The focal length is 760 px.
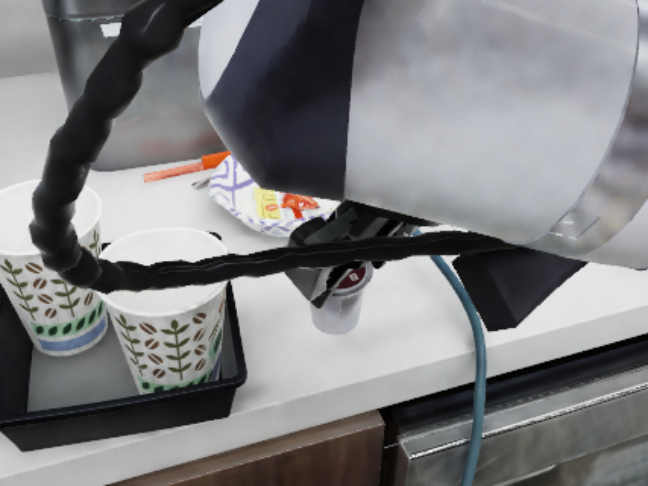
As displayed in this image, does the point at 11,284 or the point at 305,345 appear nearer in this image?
the point at 11,284

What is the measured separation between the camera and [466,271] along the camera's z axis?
1.119 ft

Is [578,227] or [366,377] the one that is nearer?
[578,227]

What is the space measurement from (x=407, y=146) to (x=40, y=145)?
717 millimetres

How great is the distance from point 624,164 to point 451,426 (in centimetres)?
43.9

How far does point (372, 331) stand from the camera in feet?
2.039

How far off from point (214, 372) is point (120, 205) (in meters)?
0.272

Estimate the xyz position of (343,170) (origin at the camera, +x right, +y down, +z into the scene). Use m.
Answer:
(0.006, -0.020, 0.212)

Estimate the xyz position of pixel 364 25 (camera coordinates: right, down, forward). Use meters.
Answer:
(0.010, -0.052, 0.180)

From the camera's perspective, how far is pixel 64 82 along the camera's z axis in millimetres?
743

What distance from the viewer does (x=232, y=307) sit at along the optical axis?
0.567 m

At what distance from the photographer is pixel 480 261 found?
332 mm

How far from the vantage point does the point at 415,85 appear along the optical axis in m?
0.193

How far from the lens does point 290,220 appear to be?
675 mm

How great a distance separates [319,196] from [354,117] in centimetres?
4.0

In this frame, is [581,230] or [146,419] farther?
[146,419]

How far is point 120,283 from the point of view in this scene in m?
0.249
